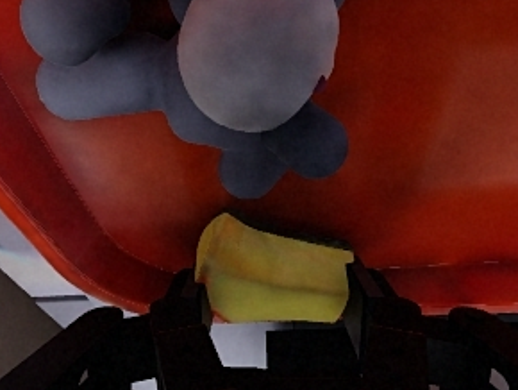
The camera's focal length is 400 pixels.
Input: In this image, is the yellow sponge at <242, 281> narrower than 70 millimetres?
A) No
B) Yes
Output: B)
Input: Quick question, how long is the yellow sponge at <242, 281>?
A) 56 millimetres
B) 119 millimetres
Output: A)
